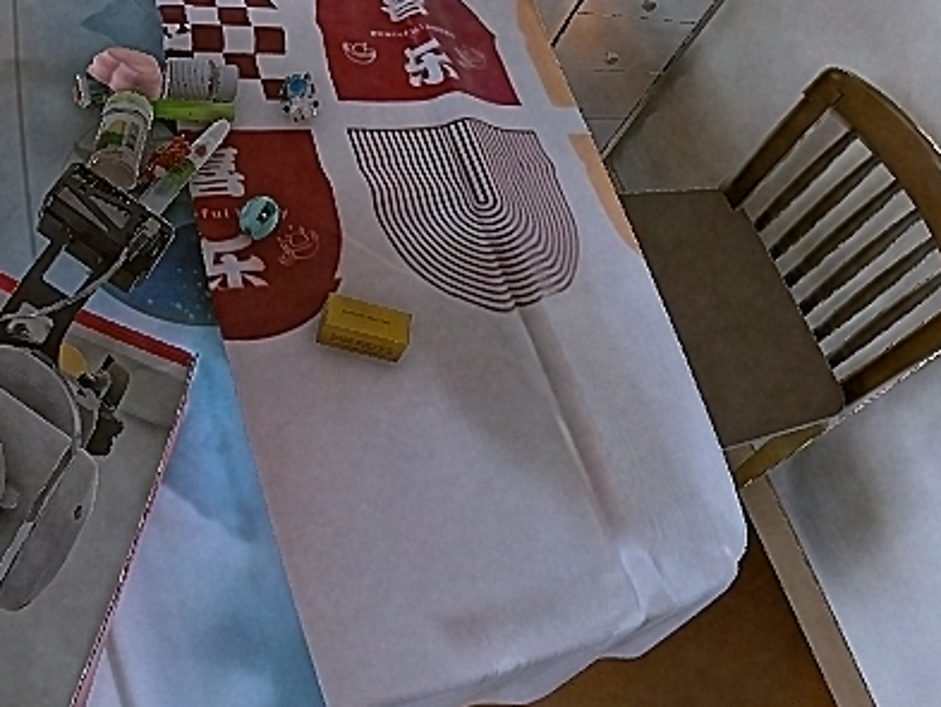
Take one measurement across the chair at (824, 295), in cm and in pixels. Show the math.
True size ≈ 43.4 cm
Endpoints: (743, 160), (883, 392)
Size in pixels = √((883 - 743)² + (392 - 160)²) = 271 px
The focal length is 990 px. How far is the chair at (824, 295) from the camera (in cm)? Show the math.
Distance from the camera = focal length · true size / size in pixels = 990 · 43.4 / 271 = 158.5 cm
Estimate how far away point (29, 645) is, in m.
0.543
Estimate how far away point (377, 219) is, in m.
0.847
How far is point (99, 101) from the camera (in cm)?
76.6
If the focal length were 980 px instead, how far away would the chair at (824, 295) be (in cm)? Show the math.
Distance from the camera = focal length · true size / size in pixels = 980 · 43.4 / 271 = 156.9 cm
